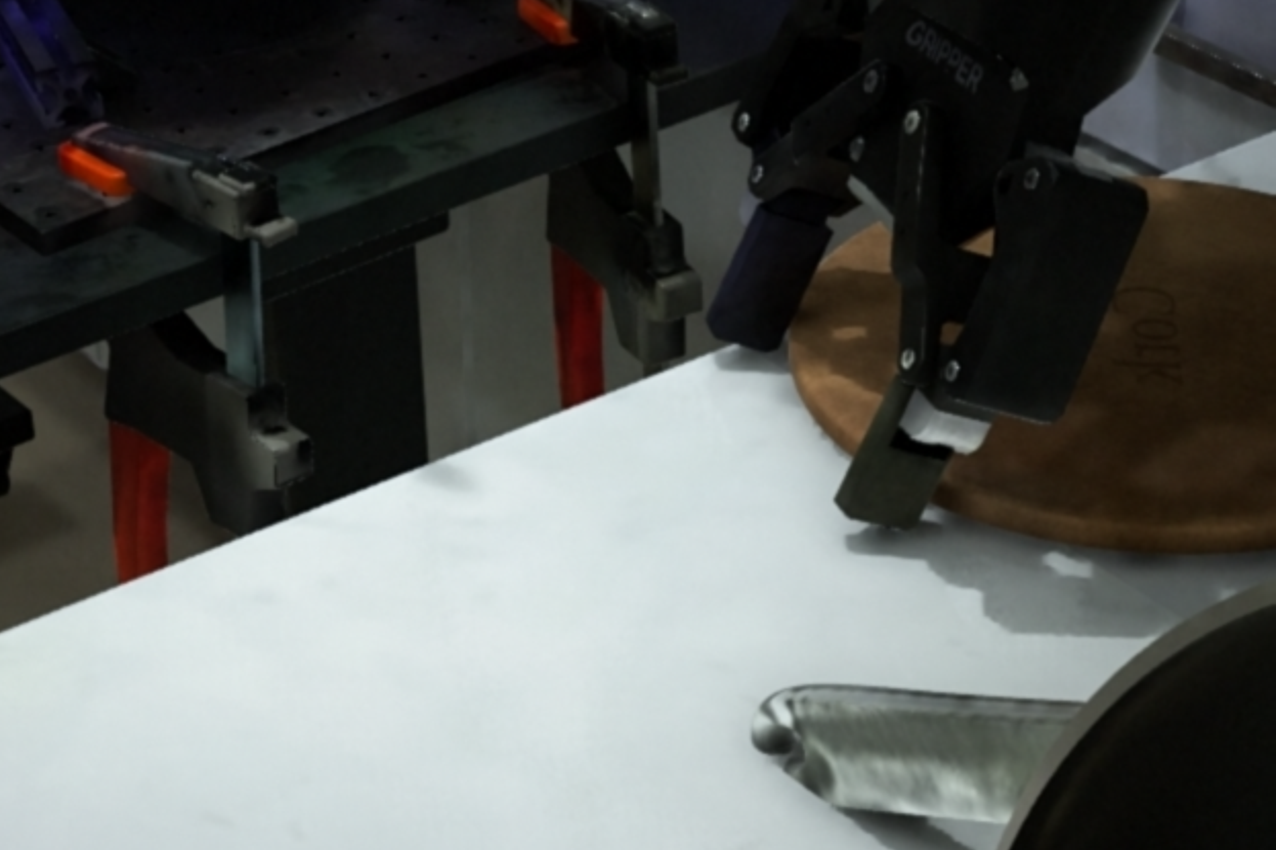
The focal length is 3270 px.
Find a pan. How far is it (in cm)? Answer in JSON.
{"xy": [877, 730], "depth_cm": 68.6}
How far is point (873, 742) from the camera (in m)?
0.688
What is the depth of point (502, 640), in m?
0.762
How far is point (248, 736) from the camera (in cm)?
73.3
